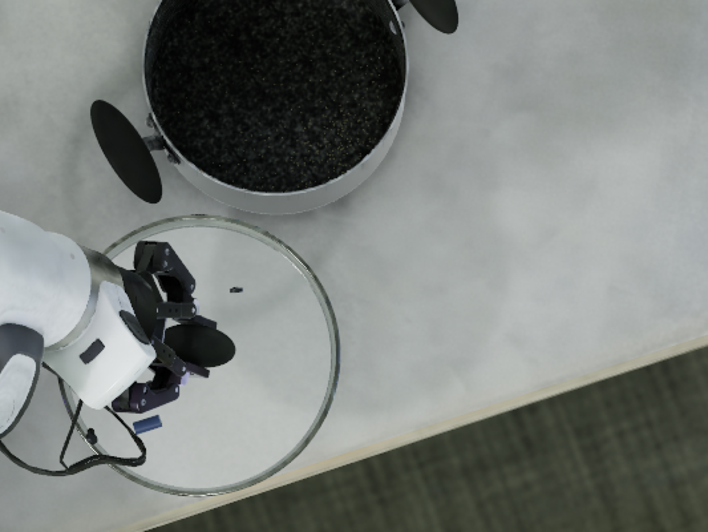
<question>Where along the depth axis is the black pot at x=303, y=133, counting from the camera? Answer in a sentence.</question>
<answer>From the viewpoint of this photo, the black pot at x=303, y=133 is 8.3 feet away.</answer>
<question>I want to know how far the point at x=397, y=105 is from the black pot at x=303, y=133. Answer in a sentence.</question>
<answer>A straight line from the point at x=397, y=105 to the black pot at x=303, y=133 would be 0.4 feet long.</answer>
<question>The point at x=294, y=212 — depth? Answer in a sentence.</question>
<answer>Looking through the camera, the point at x=294, y=212 is about 8.2 feet away.</answer>
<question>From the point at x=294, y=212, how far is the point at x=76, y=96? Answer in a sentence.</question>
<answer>As the crow flies, the point at x=294, y=212 to the point at x=76, y=96 is 0.7 feet.</answer>
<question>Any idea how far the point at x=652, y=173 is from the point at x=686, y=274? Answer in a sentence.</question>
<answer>From the point at x=652, y=173 to the point at x=686, y=274 it is 0.3 feet.</answer>
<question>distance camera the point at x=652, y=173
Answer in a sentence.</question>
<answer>The photo places the point at x=652, y=173 at a depth of 8.3 feet.</answer>
